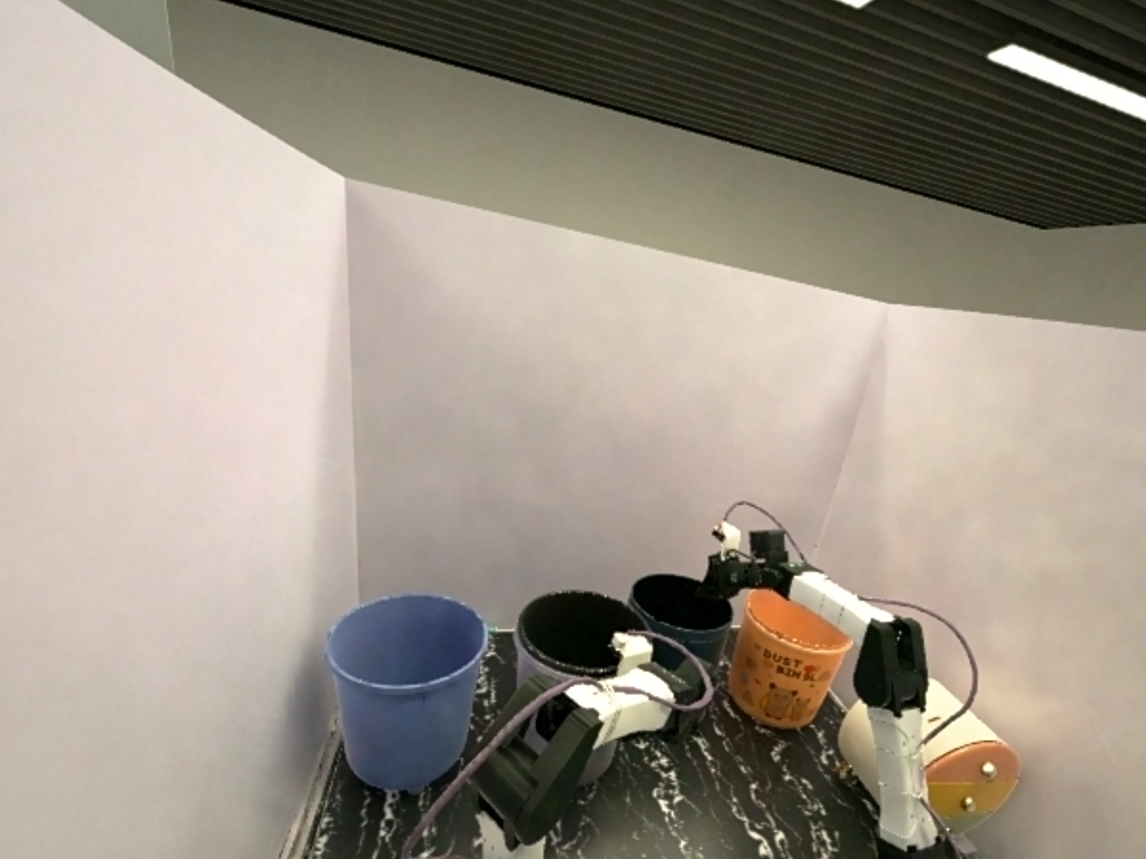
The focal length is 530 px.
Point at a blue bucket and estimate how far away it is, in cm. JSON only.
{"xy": [385, 664], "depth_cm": 98.9}
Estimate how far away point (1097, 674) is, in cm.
83.6
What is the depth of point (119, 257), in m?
0.409
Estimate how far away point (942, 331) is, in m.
1.072
